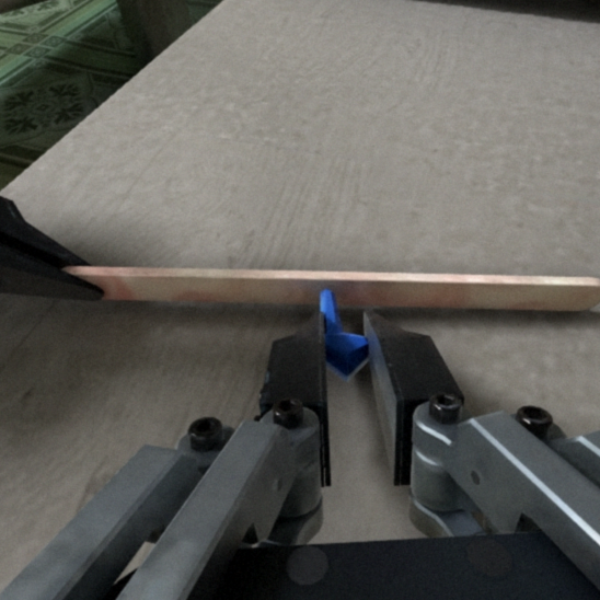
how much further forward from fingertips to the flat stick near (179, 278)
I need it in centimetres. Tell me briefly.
Around 0.8cm forward.
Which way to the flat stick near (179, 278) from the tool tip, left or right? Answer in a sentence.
It's left for the flat stick near (179, 278).
